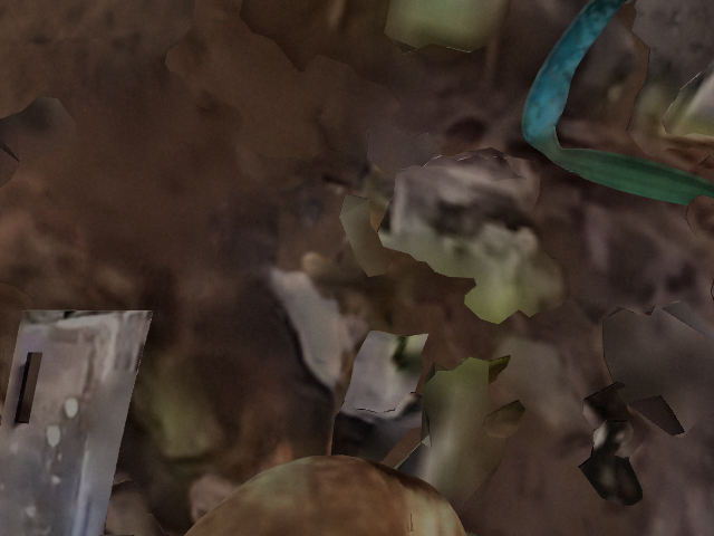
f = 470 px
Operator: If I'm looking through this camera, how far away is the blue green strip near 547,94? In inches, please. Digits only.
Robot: 5
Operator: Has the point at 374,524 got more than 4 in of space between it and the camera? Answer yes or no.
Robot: no
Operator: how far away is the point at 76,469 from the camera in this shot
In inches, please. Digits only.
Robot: 5
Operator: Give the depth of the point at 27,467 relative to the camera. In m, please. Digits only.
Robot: 0.13
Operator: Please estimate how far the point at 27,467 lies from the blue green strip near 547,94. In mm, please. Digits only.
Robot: 170
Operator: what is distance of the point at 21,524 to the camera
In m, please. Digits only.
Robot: 0.13
